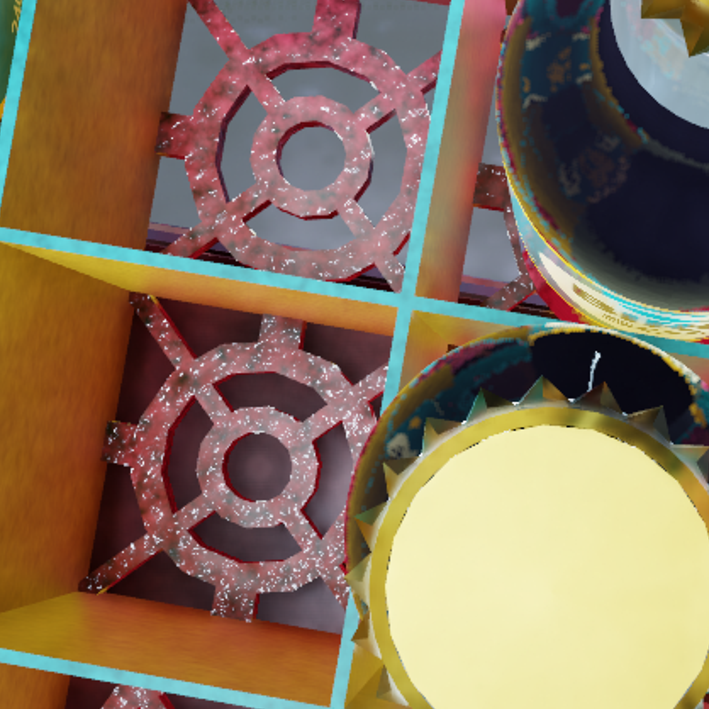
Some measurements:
closest to lens, pixel (133, 606) or the dark glass bottle at (662, 116):
the dark glass bottle at (662, 116)
extra camera distance pixel (100, 660) compared to pixel (596, 85):
77 mm
pixel (338, 116) or pixel (628, 156) in front:
pixel (628, 156)
the dark glass bottle at (662, 116) ↔ pixel (100, 660) distance:
136 mm
pixel (468, 606) observed depth:
125 mm
